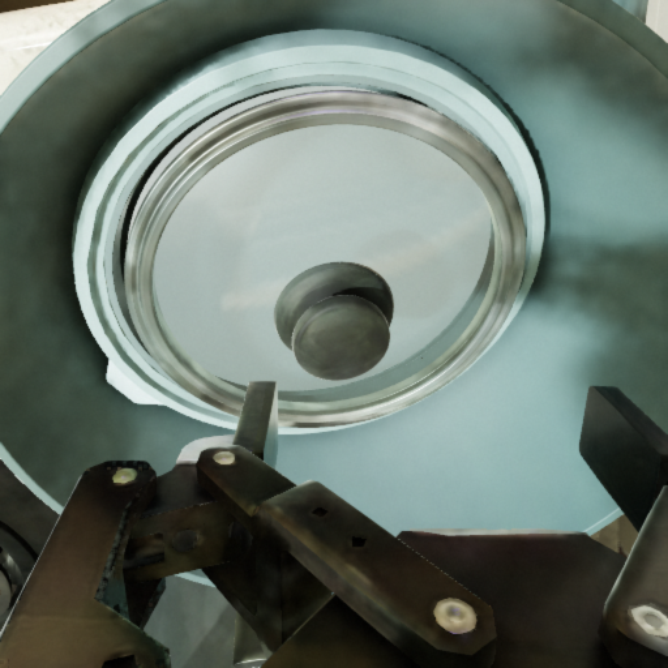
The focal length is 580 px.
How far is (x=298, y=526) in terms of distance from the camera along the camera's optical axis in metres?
0.090

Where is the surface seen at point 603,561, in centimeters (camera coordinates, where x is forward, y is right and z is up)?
(9.4, 4.4, -3.7)

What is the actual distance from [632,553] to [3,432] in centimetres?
23.5

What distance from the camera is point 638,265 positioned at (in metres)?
0.251

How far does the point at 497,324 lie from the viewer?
1.000 feet

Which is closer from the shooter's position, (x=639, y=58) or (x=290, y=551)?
(x=290, y=551)

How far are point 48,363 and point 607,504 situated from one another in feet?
0.872

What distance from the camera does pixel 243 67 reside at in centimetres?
20.1

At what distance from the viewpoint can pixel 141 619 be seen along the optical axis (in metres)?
0.106

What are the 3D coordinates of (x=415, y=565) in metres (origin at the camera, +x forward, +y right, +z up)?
(0.082, 0.012, -0.033)

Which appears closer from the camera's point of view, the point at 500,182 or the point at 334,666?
the point at 334,666

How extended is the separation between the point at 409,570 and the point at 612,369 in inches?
9.24

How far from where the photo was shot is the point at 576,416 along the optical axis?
29.8cm

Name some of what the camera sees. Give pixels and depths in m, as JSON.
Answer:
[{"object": "clear glass lid", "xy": [365, 303], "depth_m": 0.243}]

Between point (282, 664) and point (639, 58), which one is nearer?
point (282, 664)

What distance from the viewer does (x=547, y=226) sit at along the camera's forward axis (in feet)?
0.930

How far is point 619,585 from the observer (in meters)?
0.080

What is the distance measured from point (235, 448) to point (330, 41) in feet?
0.498
